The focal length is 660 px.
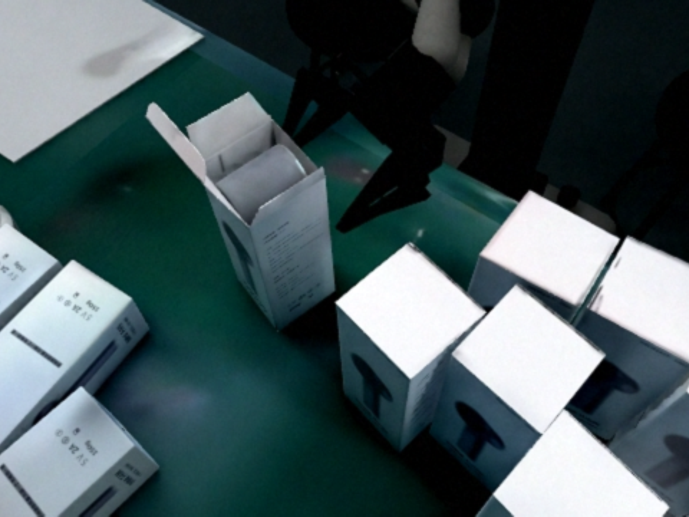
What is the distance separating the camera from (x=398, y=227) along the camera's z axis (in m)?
0.673

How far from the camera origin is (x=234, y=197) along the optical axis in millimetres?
483

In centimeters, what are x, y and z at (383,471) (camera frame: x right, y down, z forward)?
(3.3, 17.7, 55.2)

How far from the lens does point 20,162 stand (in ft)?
2.389

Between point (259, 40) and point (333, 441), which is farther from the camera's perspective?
point (259, 40)

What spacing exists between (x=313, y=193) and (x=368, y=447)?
0.224 meters

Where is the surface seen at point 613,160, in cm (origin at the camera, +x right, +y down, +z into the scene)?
(66.9, -24.4, 163.4)

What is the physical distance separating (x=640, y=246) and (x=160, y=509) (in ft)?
1.380

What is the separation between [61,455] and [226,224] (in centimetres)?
21.0

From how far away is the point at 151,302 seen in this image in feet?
2.093

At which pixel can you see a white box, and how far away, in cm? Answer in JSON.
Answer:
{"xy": [289, 223], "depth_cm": 49.6}

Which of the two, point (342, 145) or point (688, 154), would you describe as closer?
point (342, 145)

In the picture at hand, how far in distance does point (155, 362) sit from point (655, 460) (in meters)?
0.422

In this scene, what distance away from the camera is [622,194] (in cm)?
158.1

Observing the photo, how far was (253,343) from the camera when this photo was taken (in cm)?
61.3

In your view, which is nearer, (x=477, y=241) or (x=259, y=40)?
(x=477, y=241)

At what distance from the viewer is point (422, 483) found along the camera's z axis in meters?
0.546

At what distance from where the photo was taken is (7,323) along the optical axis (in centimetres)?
56.8
